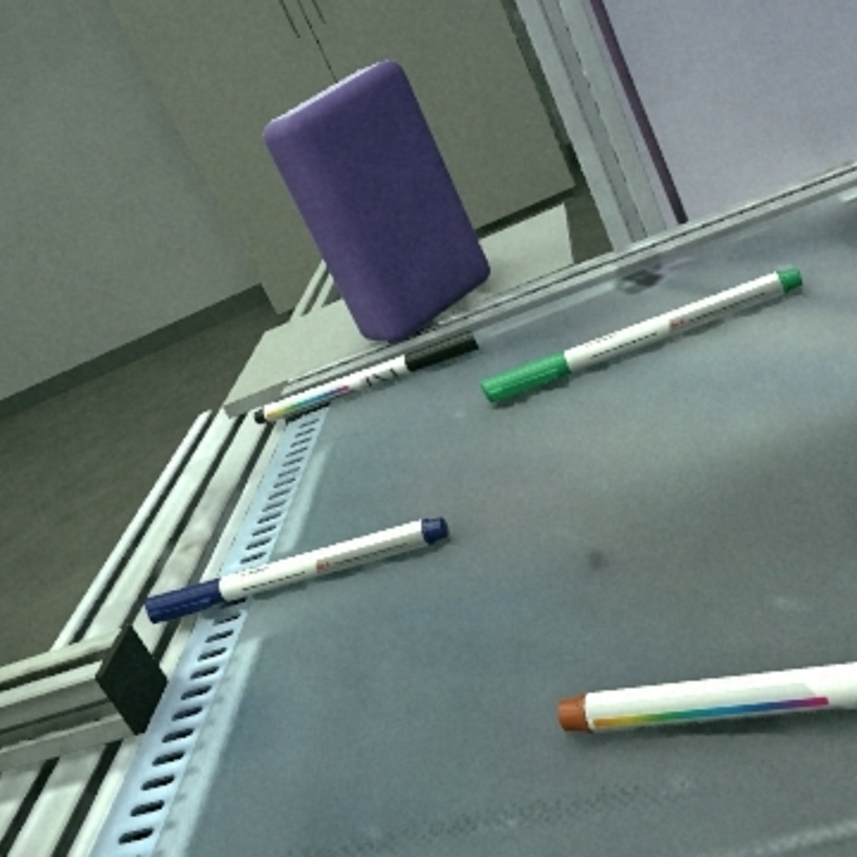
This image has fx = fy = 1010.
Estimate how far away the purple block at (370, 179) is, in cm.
56.8
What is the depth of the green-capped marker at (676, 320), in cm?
42.0
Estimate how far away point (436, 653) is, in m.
0.33
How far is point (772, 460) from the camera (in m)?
0.33
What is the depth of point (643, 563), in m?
0.32
